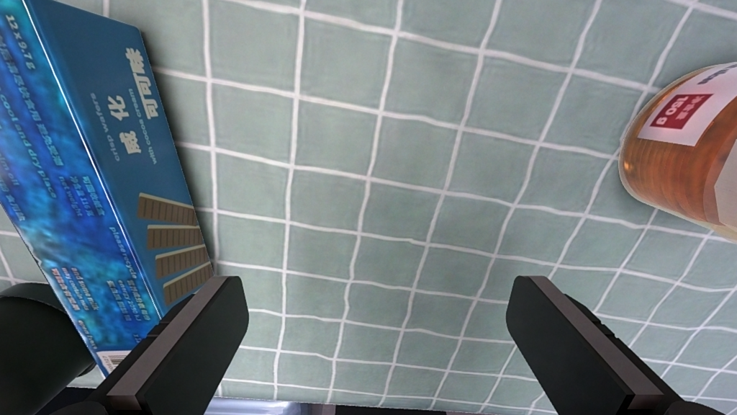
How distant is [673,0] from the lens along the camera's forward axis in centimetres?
13.0

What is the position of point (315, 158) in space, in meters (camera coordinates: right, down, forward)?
(-0.032, -0.029, 0.159)

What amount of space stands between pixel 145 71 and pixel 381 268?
174mm

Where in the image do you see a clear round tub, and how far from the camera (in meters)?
(670, 158), 0.130 meters

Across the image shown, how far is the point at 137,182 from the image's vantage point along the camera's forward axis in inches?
5.05

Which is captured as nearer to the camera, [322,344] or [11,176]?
[11,176]

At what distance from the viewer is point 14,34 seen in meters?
0.091

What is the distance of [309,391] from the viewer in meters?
0.234

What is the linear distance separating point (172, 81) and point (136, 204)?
0.069 meters

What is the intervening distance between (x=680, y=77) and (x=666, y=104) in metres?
0.027

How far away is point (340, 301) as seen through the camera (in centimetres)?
19.9

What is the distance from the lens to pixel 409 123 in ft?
0.498

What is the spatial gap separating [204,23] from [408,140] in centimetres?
12.0

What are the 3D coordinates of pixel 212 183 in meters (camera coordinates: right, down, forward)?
(-0.097, -0.015, 0.164)

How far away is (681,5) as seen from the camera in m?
0.131

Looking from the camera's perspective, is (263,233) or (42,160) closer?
(42,160)

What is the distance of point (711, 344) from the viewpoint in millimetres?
221

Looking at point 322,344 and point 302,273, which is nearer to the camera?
point 302,273
